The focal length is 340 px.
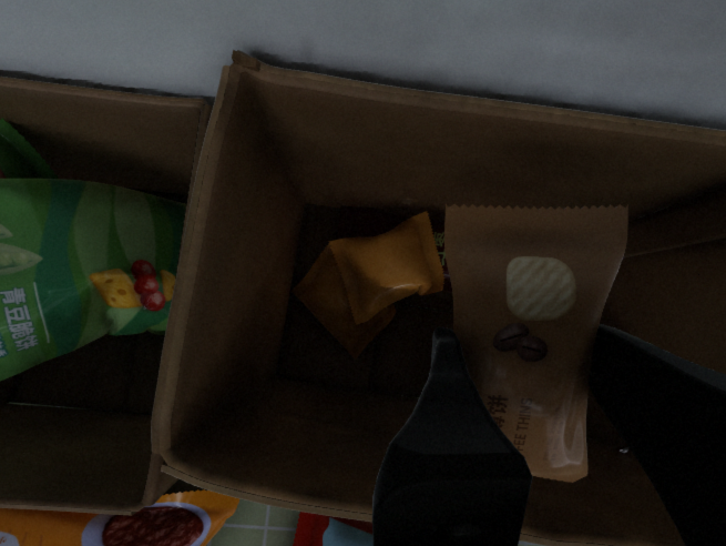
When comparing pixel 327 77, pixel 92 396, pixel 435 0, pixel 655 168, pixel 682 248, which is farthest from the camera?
pixel 92 396

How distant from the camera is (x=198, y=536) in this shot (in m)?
0.24

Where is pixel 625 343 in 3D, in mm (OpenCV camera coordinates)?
(79, 22, 96)

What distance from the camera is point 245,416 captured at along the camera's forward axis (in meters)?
0.20

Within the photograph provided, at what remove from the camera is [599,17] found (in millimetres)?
117

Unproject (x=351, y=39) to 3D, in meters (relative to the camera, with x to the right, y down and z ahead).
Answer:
(-0.003, -0.091, 0.142)

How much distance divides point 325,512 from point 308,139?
0.593 feet

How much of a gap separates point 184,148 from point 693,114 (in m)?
0.28

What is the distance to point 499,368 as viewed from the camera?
0.332 ft

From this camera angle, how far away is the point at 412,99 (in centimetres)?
14.7

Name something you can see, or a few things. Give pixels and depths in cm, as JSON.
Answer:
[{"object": "brown snack packet", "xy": [515, 264], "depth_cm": 10.1}, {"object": "golden snack packet", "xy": [389, 271], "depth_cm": 24.2}, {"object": "small yellow snack packet", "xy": [315, 292], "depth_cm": 28.4}]

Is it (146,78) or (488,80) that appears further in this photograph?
(146,78)

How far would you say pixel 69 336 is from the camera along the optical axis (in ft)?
0.71

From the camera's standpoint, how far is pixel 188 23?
0.15 m

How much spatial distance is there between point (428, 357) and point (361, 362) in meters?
0.06

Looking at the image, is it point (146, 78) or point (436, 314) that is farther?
point (436, 314)

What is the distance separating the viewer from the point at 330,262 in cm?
27.4

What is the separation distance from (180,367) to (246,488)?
0.05 m
